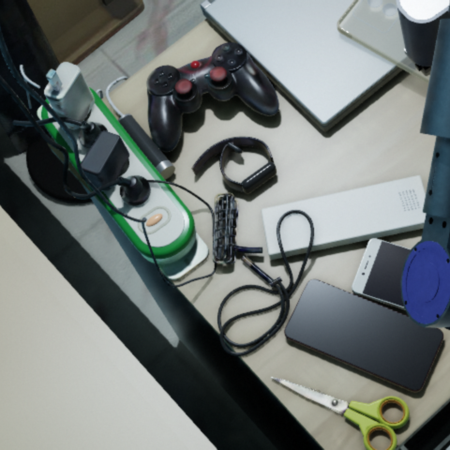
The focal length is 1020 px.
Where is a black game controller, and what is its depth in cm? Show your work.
Position in the image: (170, 94)
Opposite edges: (147, 114), (264, 73)
Span in the image = √((264 - 147)² + (114 - 73)²) = 124 px
Actual span ≈ 14.7 cm
Distance from the camera = focal length × actual span / span in the image = 1020 × 14.7 / 124 = 120.9 cm
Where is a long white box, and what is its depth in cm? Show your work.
Position in the image: (375, 201)
Opposite edges: (340, 192), (351, 243)
Span in the image = √((351 - 340)² + (243 - 192)²) = 52 px
Actual span ≈ 6.1 cm
Distance from the camera = focal length × actual span / span in the image = 1020 × 6.1 / 52 = 119.7 cm
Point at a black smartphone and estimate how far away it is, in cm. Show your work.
Position in the image: (385, 340)
Opposite edges: (296, 306), (433, 363)
Span in the image = √((433 - 296)² + (363 - 306)²) = 148 px
Actual span ≈ 16.0 cm
Distance from the camera = focal length × actual span / span in the image = 1020 × 16.0 / 148 = 110.3 cm
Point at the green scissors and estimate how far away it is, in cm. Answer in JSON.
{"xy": [309, 394], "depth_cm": 108.2}
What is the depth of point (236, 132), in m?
1.23
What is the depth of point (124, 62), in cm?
218.6
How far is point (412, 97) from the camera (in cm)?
122.4
